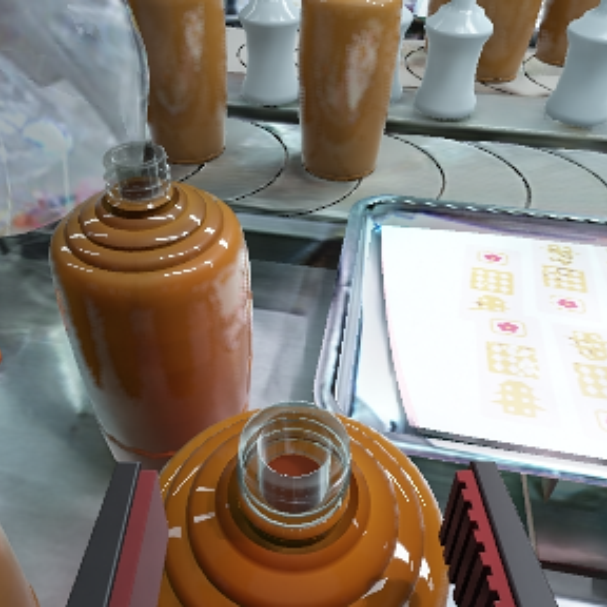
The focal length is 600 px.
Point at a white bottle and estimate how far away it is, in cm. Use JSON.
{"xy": [597, 68], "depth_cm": 61.2}
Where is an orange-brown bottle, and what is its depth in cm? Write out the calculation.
Location: (138, 367)
Opposite edges: (67, 332), (250, 271)
Apparent size = √((250 − 67)² + (332 − 271)²) = 193 px
Actual size ≈ 8.3 cm
Distance from the camera = focal length × actual size ÷ apparent size = 600 × 8.3 ÷ 193 = 25.8 cm
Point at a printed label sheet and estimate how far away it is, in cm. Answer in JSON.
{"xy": [502, 306], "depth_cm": 38.8}
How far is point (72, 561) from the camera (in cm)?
30.8
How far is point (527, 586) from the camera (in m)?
0.093
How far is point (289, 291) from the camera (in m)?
0.473
